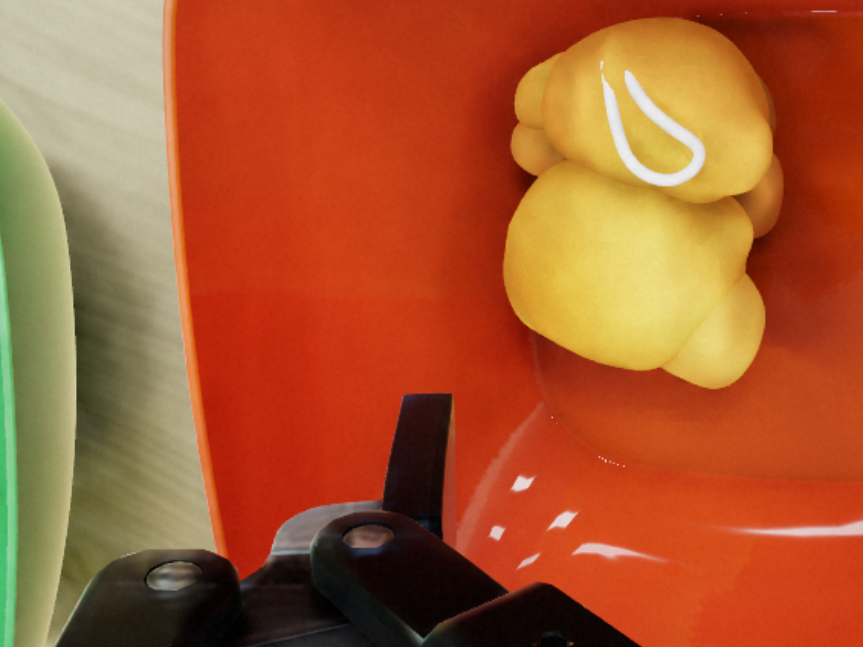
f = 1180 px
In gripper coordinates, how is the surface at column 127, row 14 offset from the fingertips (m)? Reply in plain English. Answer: About 0.124 m left, 0.044 m up and 0.141 m forward.
